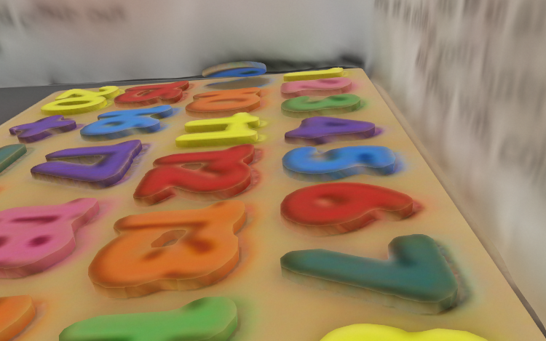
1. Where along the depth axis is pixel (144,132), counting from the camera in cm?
23.9 centimetres.
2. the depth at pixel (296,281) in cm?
12.1 centimetres.
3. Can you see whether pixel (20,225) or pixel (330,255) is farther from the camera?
Pixel (20,225).
